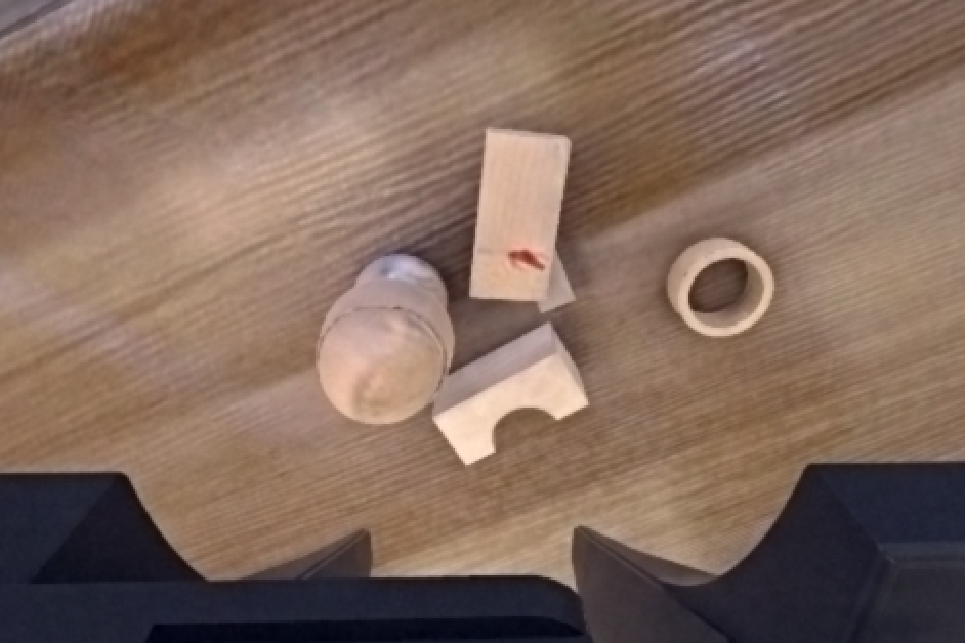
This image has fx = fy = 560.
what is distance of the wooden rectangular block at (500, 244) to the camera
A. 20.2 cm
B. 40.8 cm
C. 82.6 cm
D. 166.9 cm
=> A
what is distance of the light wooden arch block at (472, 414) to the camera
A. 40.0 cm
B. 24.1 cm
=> B
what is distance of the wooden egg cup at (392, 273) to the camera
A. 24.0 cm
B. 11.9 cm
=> A
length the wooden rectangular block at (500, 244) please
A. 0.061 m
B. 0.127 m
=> A
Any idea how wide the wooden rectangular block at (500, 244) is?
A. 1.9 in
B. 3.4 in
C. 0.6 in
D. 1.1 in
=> D
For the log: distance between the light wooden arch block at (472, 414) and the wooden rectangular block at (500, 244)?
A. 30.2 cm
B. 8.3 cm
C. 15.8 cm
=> B
